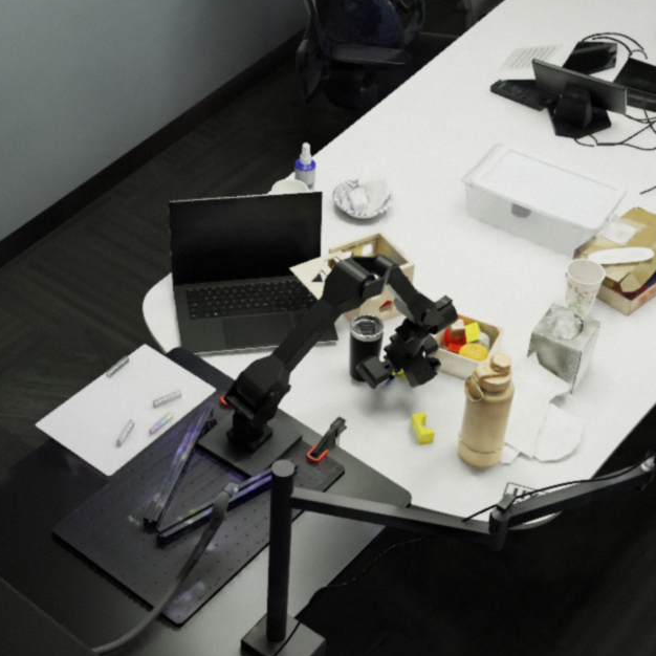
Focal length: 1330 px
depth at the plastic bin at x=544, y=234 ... 3.2 m.
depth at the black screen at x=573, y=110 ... 3.6 m.
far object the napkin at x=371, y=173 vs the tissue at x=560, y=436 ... The napkin.
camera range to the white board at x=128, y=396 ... 2.6 m.
